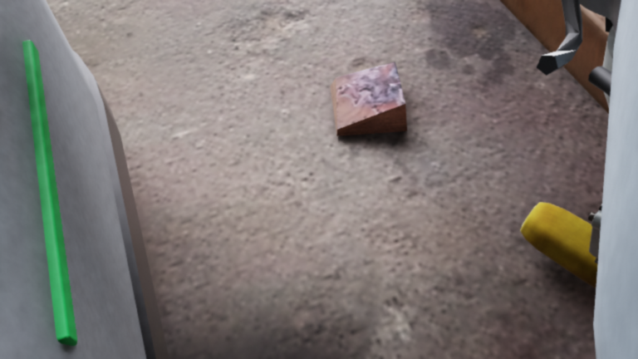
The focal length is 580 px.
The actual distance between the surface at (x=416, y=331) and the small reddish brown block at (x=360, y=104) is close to 20.0 cm.
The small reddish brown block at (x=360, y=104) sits 50.9 cm from the camera.
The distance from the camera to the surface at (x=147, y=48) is 57.9 cm.
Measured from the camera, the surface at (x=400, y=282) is 44.0 cm away.
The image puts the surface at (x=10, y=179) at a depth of 22.5 cm.
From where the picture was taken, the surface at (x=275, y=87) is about 54.6 cm away.
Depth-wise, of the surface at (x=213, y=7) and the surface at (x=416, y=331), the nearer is the surface at (x=416, y=331).
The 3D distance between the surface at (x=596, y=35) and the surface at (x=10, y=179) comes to 46.6 cm.
